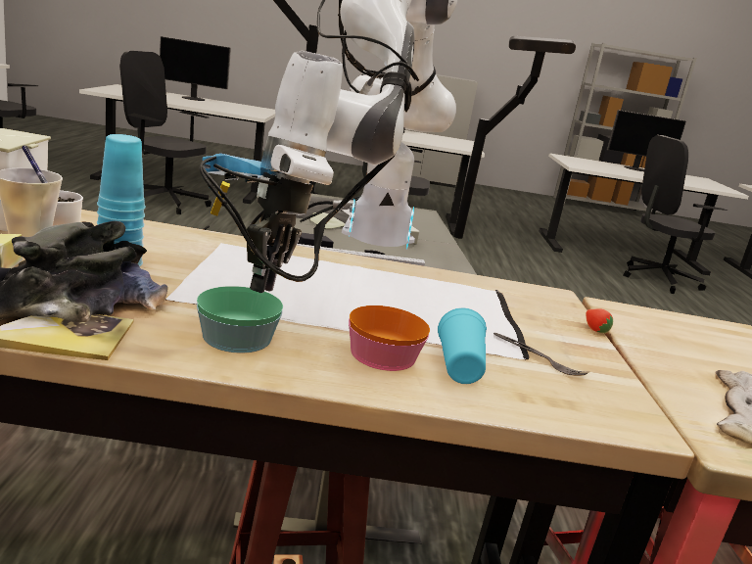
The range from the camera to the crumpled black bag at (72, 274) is 35.6 in.
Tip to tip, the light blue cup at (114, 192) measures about 5.0 in.
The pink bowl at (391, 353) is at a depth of 35.9 in.
